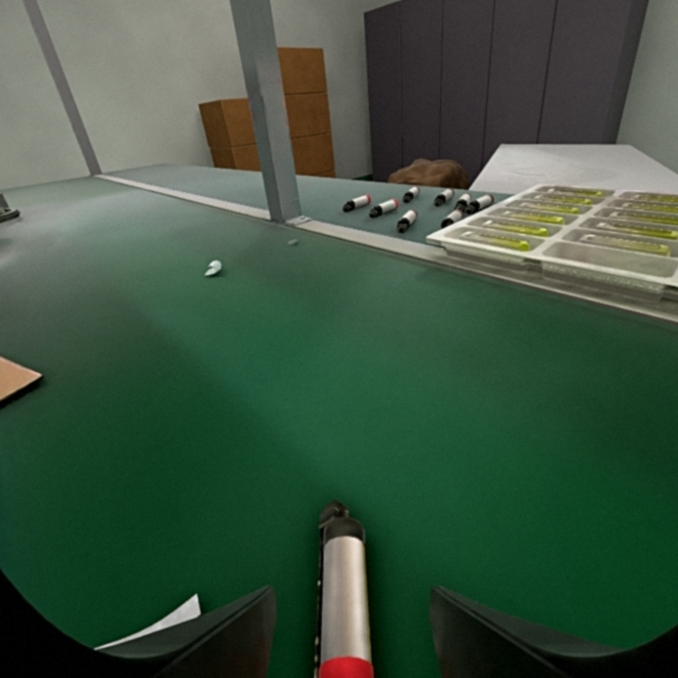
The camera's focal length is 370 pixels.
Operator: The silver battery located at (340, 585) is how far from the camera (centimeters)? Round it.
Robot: ~14 cm.
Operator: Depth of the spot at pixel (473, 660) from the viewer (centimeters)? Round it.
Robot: ~8 cm.
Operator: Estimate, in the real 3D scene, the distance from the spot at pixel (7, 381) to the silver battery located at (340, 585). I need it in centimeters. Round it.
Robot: ~30 cm.
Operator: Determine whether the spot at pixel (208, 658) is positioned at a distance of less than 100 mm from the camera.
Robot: Yes.
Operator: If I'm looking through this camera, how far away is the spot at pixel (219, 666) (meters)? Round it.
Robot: ~0.07 m.
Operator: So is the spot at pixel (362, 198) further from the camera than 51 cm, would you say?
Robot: Yes.
